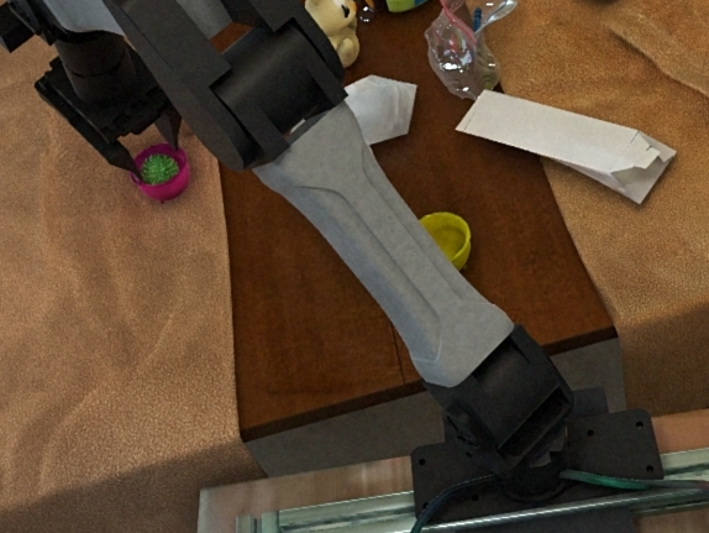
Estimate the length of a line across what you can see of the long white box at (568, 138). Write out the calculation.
True size ≈ 19.4 cm
Opposite edges: (476, 101), (659, 175)
Size in pixels = √((659 - 476)² + (175 - 101)²) = 197 px
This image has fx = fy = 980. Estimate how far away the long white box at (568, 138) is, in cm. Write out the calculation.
Distance = focal length · true size / size in pixels = 980 · 19.4 / 197 = 96.5 cm
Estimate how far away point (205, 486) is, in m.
0.917
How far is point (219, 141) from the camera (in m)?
0.610
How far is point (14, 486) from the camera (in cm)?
88.1
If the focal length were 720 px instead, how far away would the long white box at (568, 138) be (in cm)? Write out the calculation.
Distance = focal length · true size / size in pixels = 720 · 19.4 / 197 = 70.9 cm
